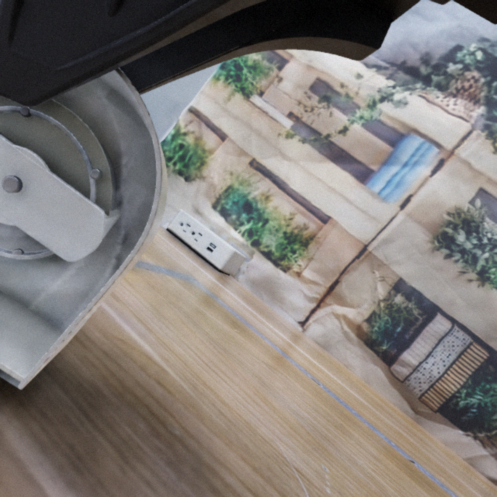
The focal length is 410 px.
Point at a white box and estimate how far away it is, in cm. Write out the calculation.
Pixel: (189, 229)
Opposite edges: (172, 219), (238, 268)
Size in the image = sqrt((238 - 172)^2 + (268 - 219)^2) = 82 px
Real size ≈ 15.3 cm
Distance = focal length * real size / size in the image = 410 * 15.3 / 82 = 76.5 cm
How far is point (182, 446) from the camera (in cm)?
16.2
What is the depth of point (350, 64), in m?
0.773
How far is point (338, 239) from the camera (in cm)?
70.2
